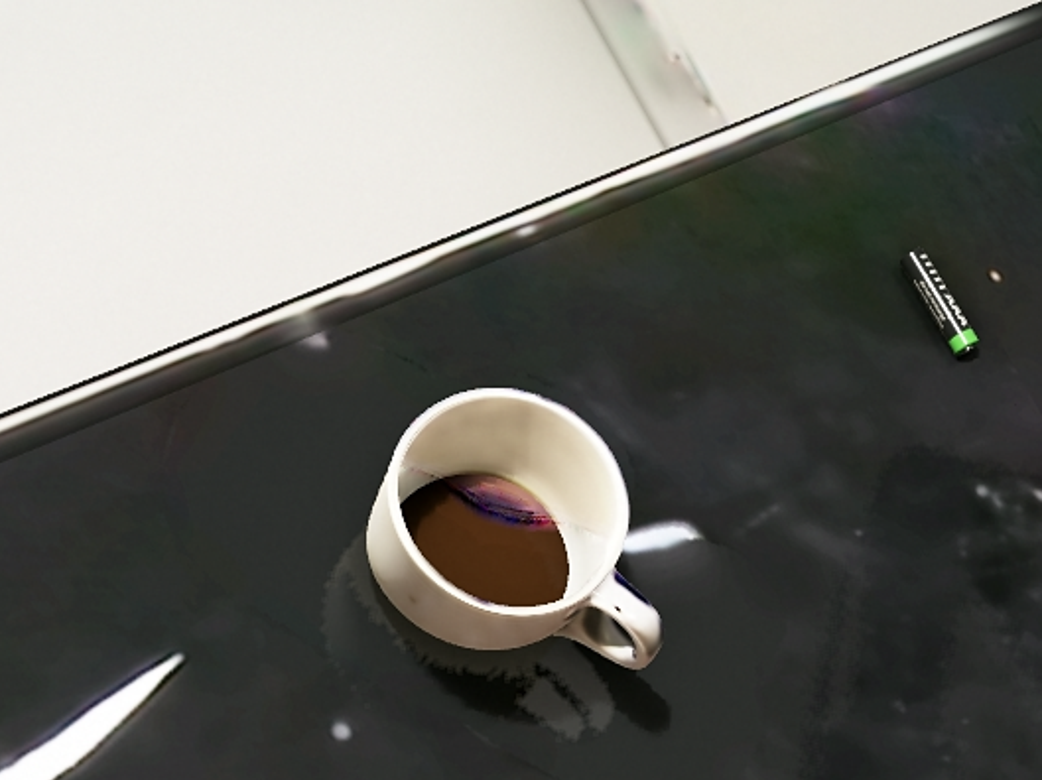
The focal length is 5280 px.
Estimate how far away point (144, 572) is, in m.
1.92
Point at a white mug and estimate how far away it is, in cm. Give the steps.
Pixel: (499, 566)
Endpoints: (507, 649), (539, 393)
Size in the image = sqrt((539 - 507)^2 + (649 - 393)^2) = 258 px
Actual size ≈ 9.3 cm
Distance from the camera = focal length * actual size / size in the image = 5280 * 9.3 / 258 = 190.3 cm
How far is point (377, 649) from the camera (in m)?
1.93
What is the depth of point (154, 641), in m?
1.91
